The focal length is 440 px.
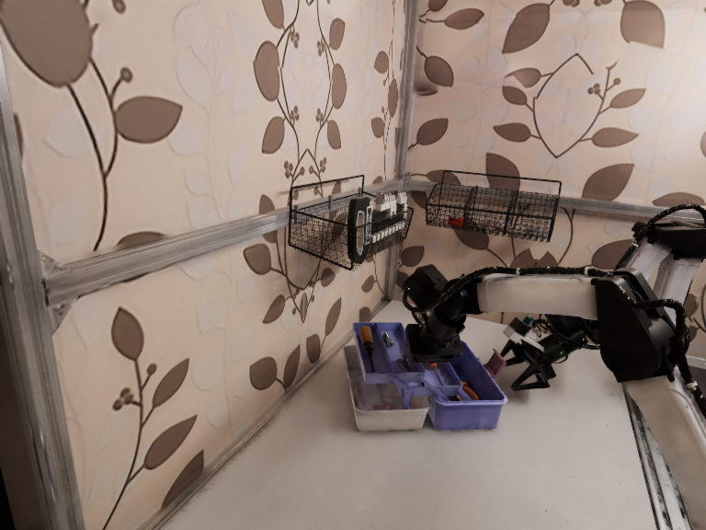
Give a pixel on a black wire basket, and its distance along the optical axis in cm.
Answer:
[361, 192], 116.5 cm

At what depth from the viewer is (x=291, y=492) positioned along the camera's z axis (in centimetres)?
73.9

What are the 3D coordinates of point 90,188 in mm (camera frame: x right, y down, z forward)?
(-304, -89, 514)

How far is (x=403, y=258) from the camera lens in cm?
158.8

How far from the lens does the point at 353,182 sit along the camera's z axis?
1.192 m

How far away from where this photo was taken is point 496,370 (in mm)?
1012

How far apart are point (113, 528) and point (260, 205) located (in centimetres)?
54.8

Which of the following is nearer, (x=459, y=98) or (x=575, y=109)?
(x=575, y=109)

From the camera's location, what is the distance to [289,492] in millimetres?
738

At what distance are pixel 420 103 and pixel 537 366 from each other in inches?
35.00

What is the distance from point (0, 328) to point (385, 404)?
2.378ft

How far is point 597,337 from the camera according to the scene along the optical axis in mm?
984

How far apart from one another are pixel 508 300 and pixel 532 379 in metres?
0.558

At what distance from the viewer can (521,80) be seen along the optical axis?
1.291 metres

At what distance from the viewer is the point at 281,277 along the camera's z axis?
93.6 cm

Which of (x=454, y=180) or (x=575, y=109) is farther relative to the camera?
(x=454, y=180)

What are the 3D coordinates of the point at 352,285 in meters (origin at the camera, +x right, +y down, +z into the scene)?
(-0.001, 0.061, 1.316)

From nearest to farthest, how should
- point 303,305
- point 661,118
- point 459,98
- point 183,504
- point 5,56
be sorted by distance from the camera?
point 5,56, point 183,504, point 303,305, point 661,118, point 459,98
